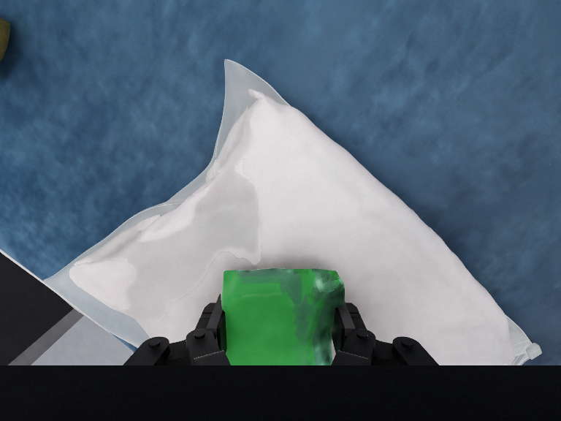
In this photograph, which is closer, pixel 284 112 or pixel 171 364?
pixel 171 364

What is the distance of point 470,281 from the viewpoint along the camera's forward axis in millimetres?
207

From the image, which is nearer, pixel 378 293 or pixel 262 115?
pixel 262 115

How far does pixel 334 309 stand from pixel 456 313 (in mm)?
84

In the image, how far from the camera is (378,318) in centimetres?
20.2

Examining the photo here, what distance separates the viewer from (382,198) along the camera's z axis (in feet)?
0.617

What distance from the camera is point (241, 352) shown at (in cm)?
17.5

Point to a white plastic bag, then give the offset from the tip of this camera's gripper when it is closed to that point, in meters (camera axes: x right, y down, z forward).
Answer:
[162, 281], offset (-0.070, -0.016, 0.003)

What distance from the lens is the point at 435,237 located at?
0.203 metres

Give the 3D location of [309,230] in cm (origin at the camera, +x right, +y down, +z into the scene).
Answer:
(1.6, 1.1, 18.3)

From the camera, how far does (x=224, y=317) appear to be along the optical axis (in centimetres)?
17.0

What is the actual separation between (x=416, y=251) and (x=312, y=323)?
7.4cm

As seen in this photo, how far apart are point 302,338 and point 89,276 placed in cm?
13.3

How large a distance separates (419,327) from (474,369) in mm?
187

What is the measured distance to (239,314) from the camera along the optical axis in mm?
170

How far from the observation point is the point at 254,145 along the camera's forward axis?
17.7 cm

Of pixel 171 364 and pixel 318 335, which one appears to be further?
pixel 318 335

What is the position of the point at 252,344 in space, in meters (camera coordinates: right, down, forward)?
(-0.015, 0.070, 0.173)
